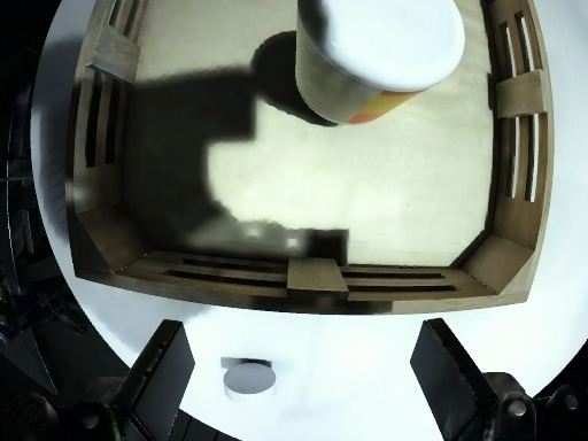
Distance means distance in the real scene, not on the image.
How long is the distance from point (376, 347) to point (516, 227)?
0.140 metres

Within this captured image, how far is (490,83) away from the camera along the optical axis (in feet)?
0.469

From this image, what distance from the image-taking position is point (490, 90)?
14.4 cm

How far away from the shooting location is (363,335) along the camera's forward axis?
18.3 centimetres

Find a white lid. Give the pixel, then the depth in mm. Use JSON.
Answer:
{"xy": [262, 381], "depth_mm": 163}

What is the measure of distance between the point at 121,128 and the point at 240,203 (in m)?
0.104

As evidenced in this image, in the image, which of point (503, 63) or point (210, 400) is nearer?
point (503, 63)

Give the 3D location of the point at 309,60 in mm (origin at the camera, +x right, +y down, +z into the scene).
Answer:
(5, -53, 75)

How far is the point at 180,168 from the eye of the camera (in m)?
0.157

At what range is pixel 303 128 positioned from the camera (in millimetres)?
152

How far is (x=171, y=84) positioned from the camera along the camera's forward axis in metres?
0.146

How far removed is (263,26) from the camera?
139 mm

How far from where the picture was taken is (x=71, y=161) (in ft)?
0.351

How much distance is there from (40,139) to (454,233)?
14.10 inches

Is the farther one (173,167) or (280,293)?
(173,167)

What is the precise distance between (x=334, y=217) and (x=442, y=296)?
0.266 feet

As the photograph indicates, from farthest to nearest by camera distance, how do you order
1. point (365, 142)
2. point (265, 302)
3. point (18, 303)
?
point (18, 303) > point (365, 142) > point (265, 302)

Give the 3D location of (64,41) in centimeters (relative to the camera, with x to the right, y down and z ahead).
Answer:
(-21.2, -16.6, 13.4)
